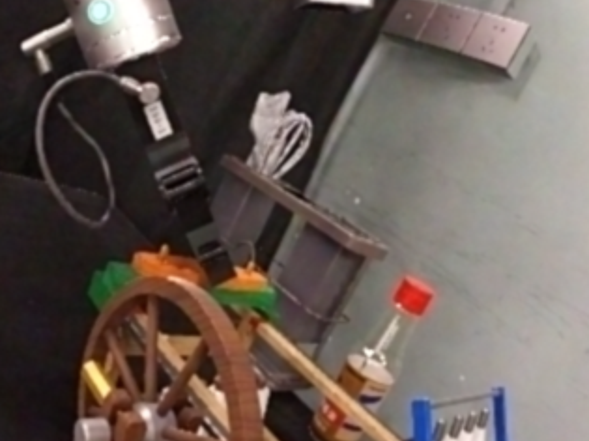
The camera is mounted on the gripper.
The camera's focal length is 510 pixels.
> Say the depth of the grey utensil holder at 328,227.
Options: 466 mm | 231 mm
466 mm
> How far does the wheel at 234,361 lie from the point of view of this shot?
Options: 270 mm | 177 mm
177 mm
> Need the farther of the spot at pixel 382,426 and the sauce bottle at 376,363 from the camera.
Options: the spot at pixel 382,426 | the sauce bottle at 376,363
the sauce bottle at 376,363
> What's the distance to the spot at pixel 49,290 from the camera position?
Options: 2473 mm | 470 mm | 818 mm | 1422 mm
470 mm
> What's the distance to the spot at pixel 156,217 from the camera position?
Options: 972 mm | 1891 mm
972 mm
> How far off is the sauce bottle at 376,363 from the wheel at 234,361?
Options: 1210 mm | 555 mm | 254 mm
254 mm
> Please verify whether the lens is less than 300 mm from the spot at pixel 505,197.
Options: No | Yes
No
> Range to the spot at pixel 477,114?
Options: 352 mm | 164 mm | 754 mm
754 mm
